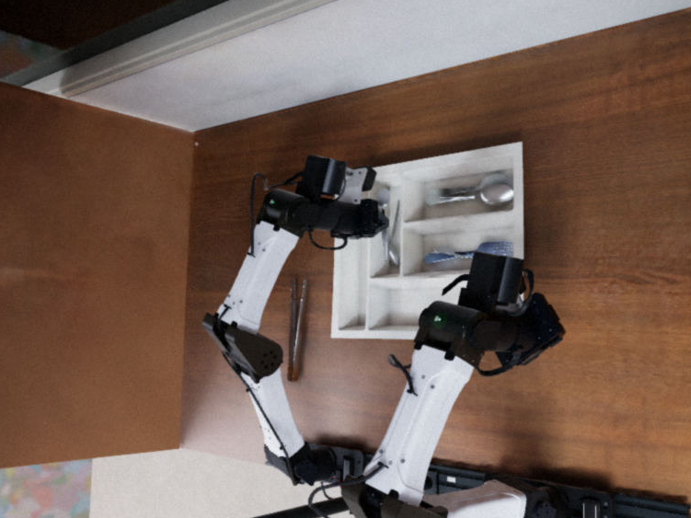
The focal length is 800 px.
am i right that point column 203, row 238 is further from camera than the silver spoon at column 491, row 191 yes
am i right that point column 651, row 126 is further from camera than point column 189, row 464 no
am i right that point column 116, row 131 is further from camera than point column 254, row 491 no
am i right that point column 566, row 5 is further from camera than point column 282, row 123 no
The silver spoon at column 491, row 191 is how far from point column 566, row 5? [feet] ~1.1 ft
